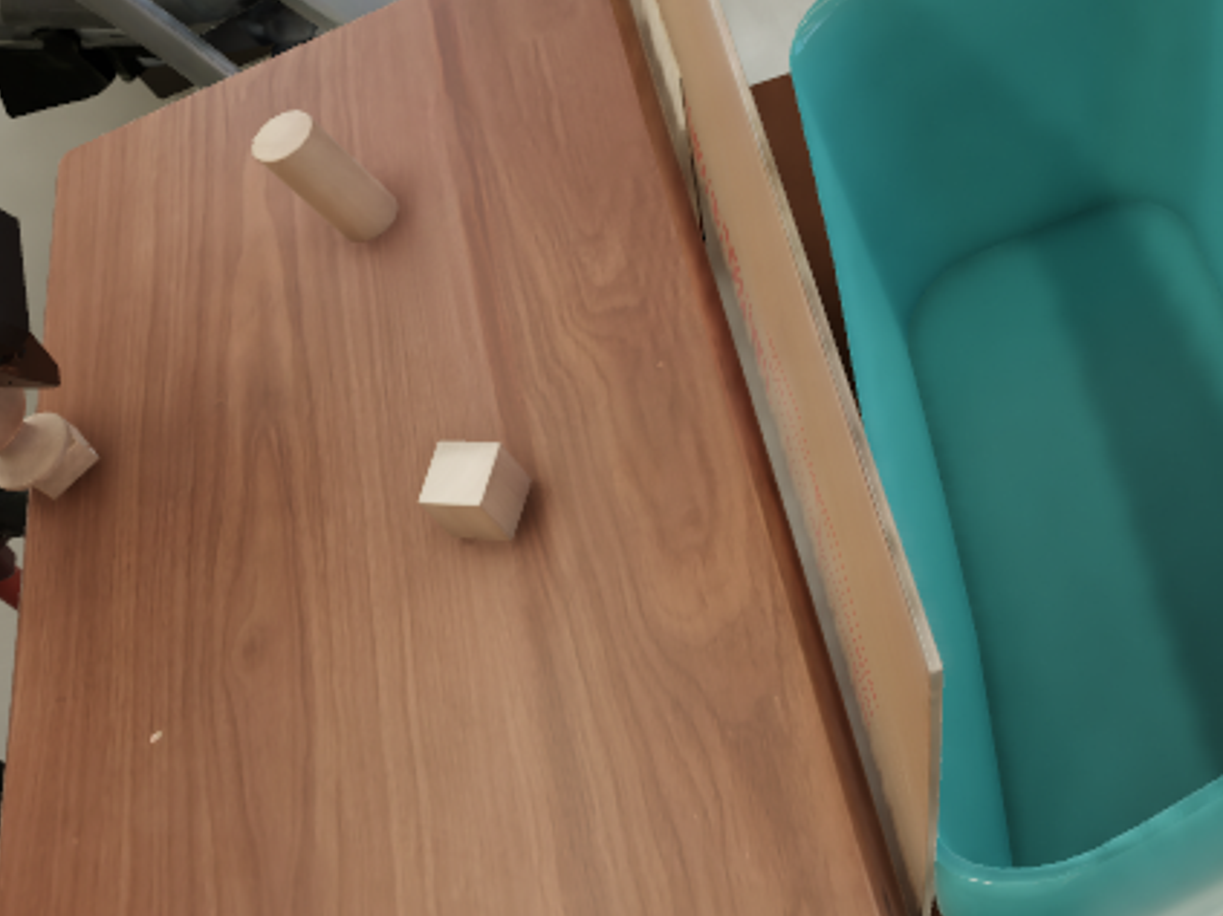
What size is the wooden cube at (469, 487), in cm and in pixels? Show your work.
Actual size: about 4.0 cm
Endpoints: (427, 473), (523, 505)
Size in pixels = sqrt((523 - 427)^2 + (505 - 473)^2) = 101 px
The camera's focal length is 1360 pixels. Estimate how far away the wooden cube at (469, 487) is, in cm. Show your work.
Distance = focal length * actual size / size in pixels = 1360 * 4.0 / 101 = 53.9 cm
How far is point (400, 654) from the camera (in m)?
0.537
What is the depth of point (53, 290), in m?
0.727
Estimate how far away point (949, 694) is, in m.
0.519
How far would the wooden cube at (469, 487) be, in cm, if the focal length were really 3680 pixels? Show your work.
Distance = focal length * actual size / size in pixels = 3680 * 4.0 / 101 = 145.7 cm
